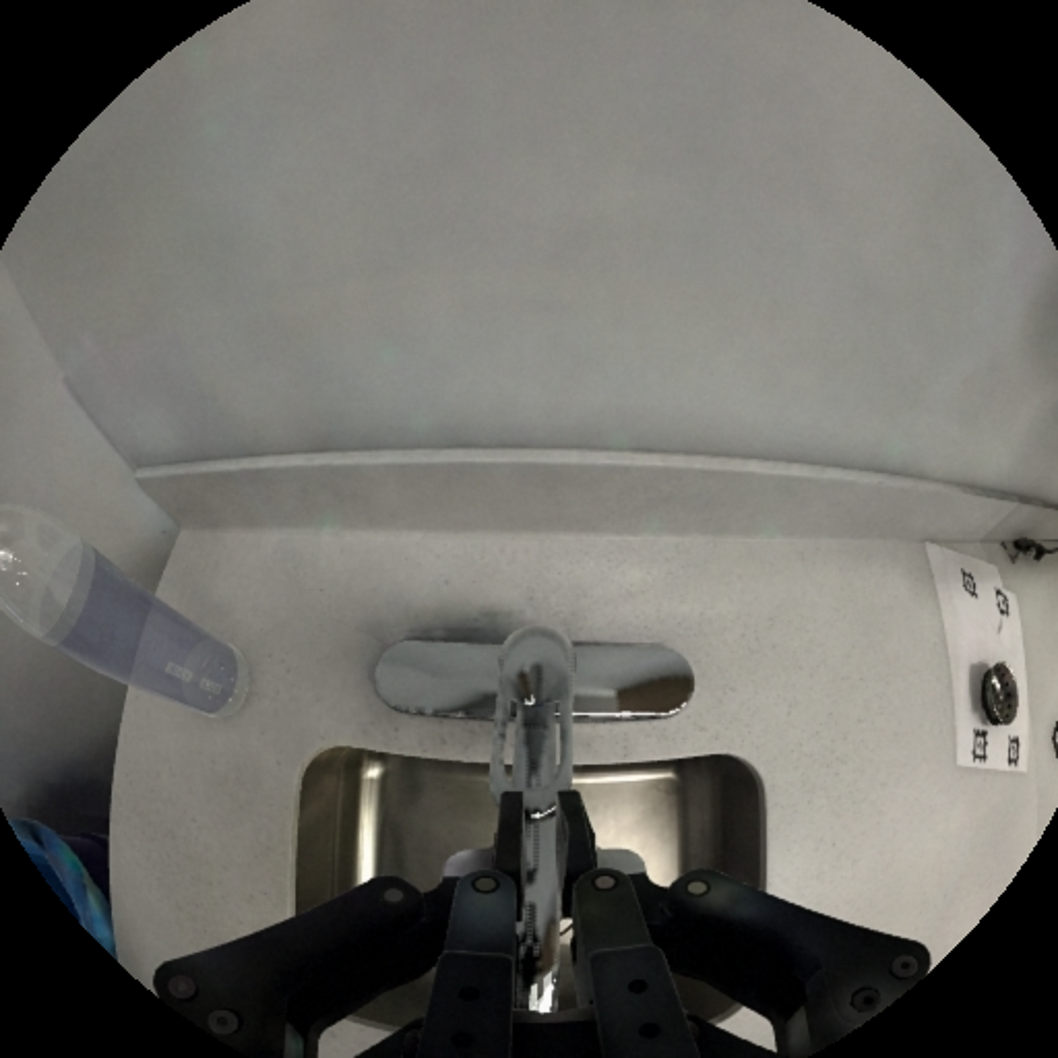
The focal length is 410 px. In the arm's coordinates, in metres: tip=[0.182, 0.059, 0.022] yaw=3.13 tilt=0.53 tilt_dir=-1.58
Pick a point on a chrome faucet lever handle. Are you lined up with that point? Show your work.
Chrome faucet lever handle: pixel (532, 676)
Going straight down, the gripper lands at: (539, 808)
Offset right in the image ~ -0.003 m
Offset up in the image ~ 0.064 m
Image right, in the arm's axes = (cos(yaw), sin(yaw)) = (cos(3.13), sin(3.13)) = (-1.000, 0.012)
Image up, in the arm's axes = (-sin(yaw), cos(yaw)) = (-0.012, -1.000)
Move = offset right * image right + offset up * image up = -0.003 * (-1.000, 0.012) + 0.064 * (-0.012, -1.000) = (0.002, -0.064) m
Target = tip + move = (0.182, 0.059) + (0.002, -0.064) = (0.184, -0.005) m
Distance to move = sqrt(0.002**2 + (-0.064)**2) = 0.064 m
Lined up (within 0.02 m)? 0.064 >= 0.02, so no
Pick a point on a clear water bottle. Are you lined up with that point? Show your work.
Clear water bottle: pixel (131, 635)
Going straight down, the gripper lands at: (539, 808)
Offset right in the image ~ -0.254 m
Offset up in the image ~ 0.051 m
Image right, in the arm's axes = (cos(yaw), sin(yaw)) = (cos(3.13), sin(3.13)) = (-1.000, 0.012)
Image up, in the arm's axes = (-sin(yaw), cos(yaw)) = (-0.012, -1.000)
Move = offset right * image right + offset up * image up = -0.254 * (-1.000, 0.012) + 0.051 * (-0.012, -1.000) = (0.253, -0.054) m
Target = tip + move = (0.182, 0.059) + (0.253, -0.054) = (0.435, 0.005) m
Distance to move = sqrt(0.253**2 + (-0.054)**2) = 0.259 m
Lined up (within 0.02 m)? 0.259 >= 0.02, so no
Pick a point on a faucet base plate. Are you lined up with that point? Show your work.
Faucet base plate: pixel (449, 682)
Going straight down, the gripper lands at: (539, 808)
Offset right in the image ~ -0.064 m
Offset up in the image ~ 0.077 m
Image right, in the arm's axes = (cos(yaw), sin(yaw)) = (cos(3.13), sin(3.13)) = (-1.000, 0.012)
Image up, in the arm's axes = (-sin(yaw), cos(yaw)) = (-0.012, -1.000)
Move = offset right * image right + offset up * image up = -0.064 * (-1.000, 0.012) + 0.077 * (-0.012, -1.000) = (0.063, -0.078) m
Target = tip + move = (0.182, 0.059) + (0.063, -0.078) = (0.245, -0.019) m
Distance to move = sqrt(0.063**2 + (-0.078)**2) = 0.100 m
Lined up (within 0.02 m)? 0.100 >= 0.02, so no
